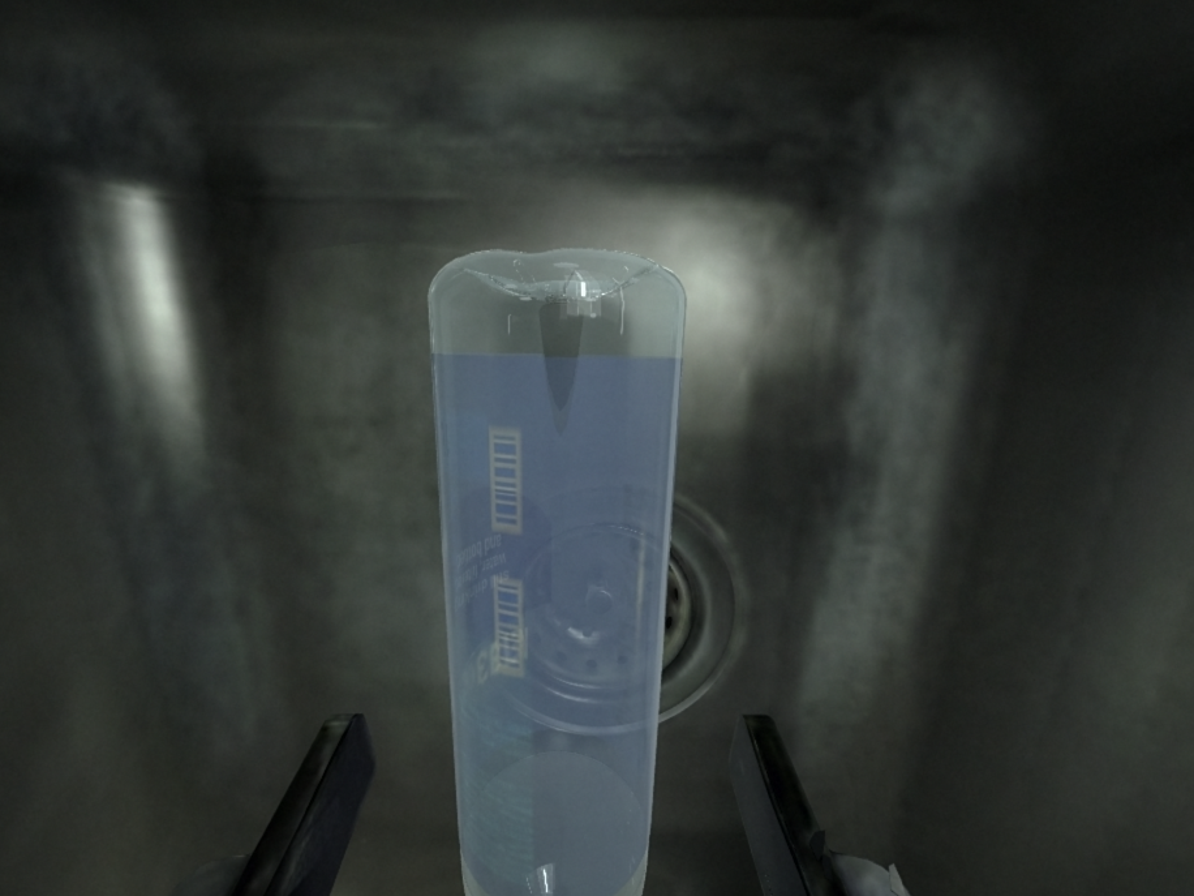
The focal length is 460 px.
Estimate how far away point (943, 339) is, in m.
0.151
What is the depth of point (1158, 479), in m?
0.100
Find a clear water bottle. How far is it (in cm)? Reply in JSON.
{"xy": [546, 553], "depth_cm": 11.1}
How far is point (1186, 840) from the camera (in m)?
0.095
